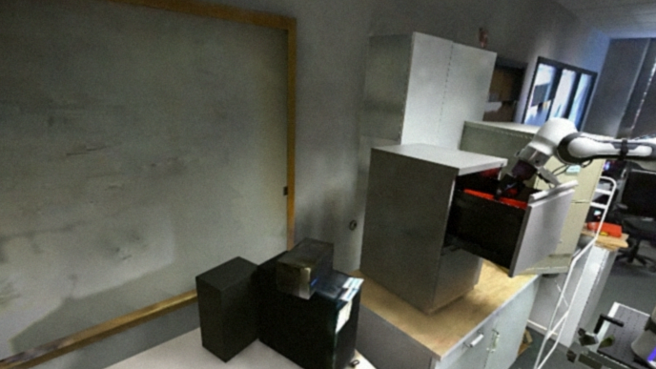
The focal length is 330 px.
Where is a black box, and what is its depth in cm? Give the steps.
Location: (225, 297)
Opposite edges: (226, 262), (228, 361)
Size in the image = sqrt((228 - 226)^2 + (361 - 262)^2) = 99 px
Physical size ≈ 41.0 cm
Distance = focal length * physical size / size in the image = 330 * 41.0 / 99 = 136.7 cm
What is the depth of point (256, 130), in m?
1.522
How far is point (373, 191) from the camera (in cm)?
162.4
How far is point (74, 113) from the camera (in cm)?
106.2
